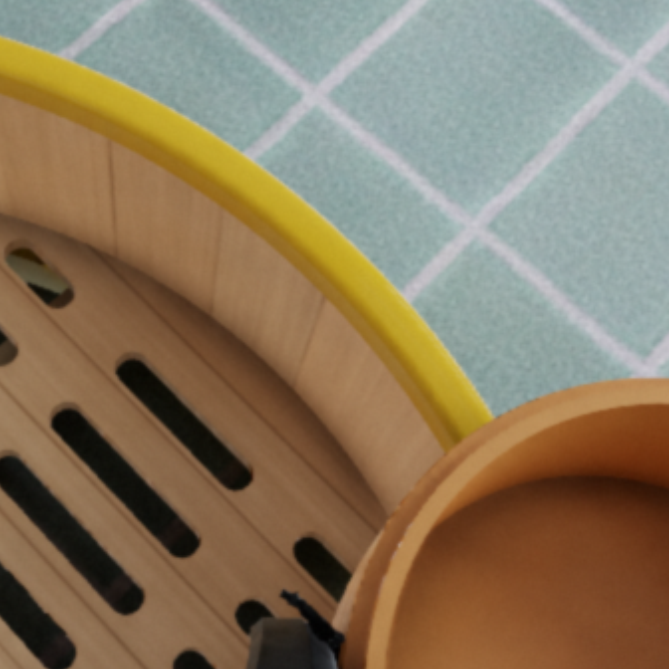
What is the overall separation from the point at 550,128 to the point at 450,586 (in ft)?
0.430

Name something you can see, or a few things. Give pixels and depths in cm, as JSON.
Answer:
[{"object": "yellow rimmed steamer basket", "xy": [156, 273], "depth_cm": 20.7}]

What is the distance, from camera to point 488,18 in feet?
0.841

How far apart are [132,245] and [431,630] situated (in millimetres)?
89

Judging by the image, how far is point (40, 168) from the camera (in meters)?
0.189

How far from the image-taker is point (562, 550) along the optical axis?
0.467ft

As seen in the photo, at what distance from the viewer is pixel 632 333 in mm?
237

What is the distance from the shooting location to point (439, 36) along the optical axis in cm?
25.4

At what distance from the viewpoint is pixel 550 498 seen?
14.4 cm

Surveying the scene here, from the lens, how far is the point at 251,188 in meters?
0.163

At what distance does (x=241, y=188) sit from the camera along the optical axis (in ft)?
0.533

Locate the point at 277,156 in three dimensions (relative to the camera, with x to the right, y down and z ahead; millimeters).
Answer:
(-11, -33, 240)

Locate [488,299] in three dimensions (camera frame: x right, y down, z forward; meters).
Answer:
(0.027, -0.006, 0.236)
